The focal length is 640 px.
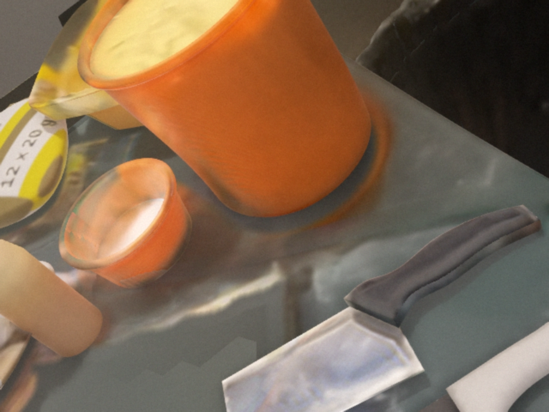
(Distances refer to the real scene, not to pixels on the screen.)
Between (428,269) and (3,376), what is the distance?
0.361m

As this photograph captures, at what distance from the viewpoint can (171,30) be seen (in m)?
0.491

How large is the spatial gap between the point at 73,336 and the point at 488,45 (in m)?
0.717

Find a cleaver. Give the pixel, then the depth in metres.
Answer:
[377, 344], 0.439 metres

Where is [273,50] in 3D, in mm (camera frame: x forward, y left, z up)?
(486, 1, 118)

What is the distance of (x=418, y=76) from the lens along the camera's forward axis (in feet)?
3.056

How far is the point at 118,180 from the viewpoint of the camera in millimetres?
636

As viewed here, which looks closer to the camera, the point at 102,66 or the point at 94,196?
the point at 102,66

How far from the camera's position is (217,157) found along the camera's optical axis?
1.751ft

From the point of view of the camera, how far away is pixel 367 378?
1.395 feet

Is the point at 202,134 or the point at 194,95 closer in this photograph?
the point at 194,95

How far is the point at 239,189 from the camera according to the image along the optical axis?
1.866 feet

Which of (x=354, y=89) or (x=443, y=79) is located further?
(x=443, y=79)

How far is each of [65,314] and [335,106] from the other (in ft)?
0.978

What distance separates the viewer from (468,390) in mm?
380

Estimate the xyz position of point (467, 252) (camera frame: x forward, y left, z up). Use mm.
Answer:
(441, -133, -32)

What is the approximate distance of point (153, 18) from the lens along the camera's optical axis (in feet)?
1.716

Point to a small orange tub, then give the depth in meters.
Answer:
(98, 234), 0.640 meters

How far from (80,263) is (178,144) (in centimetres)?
14.0
